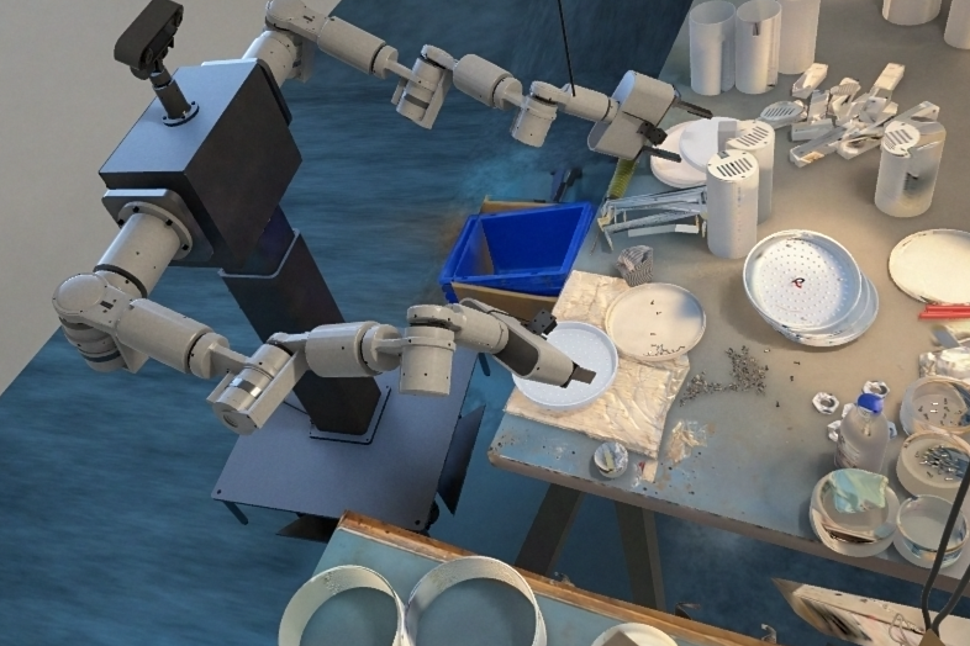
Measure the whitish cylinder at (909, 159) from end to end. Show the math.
Real span ≈ 17.2 cm
Edge pixels: (898, 216), (918, 116)
Span in pixels = √((918 - 898)² + (216 - 116)²) = 102 px
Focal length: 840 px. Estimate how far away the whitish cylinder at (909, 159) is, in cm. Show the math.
Depth = focal length × real span / span in pixels = 840 × 17.2 / 102 = 141.6 cm
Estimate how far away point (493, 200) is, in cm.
257.8
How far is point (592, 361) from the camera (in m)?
1.40
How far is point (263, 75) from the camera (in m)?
1.55
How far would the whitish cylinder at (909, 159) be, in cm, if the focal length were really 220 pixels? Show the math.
Depth = focal length × real span / span in pixels = 220 × 17.2 / 102 = 37.1 cm
